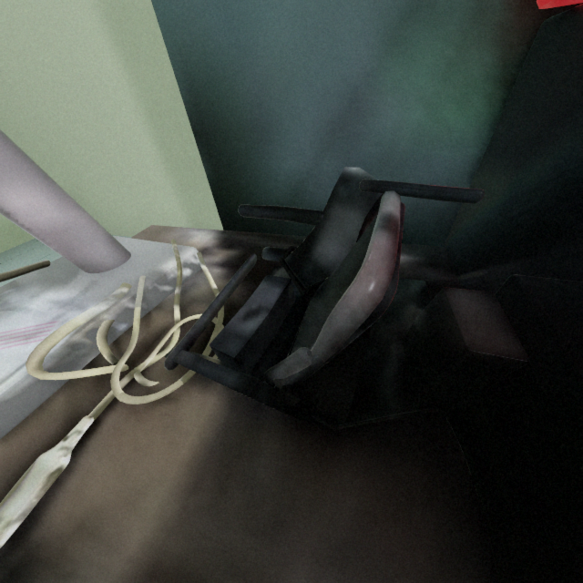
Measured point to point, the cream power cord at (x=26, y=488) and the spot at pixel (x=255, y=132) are 13 inches apart.
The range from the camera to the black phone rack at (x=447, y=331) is 4 inches.
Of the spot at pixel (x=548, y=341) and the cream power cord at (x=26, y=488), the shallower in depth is the spot at pixel (x=548, y=341).
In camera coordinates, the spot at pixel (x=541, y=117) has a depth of 5 inches.
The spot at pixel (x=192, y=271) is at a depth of 9 inches.
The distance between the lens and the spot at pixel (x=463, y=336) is 3 inches.
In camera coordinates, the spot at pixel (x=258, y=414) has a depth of 5 inches.
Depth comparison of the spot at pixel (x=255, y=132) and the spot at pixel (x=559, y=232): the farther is the spot at pixel (x=255, y=132).
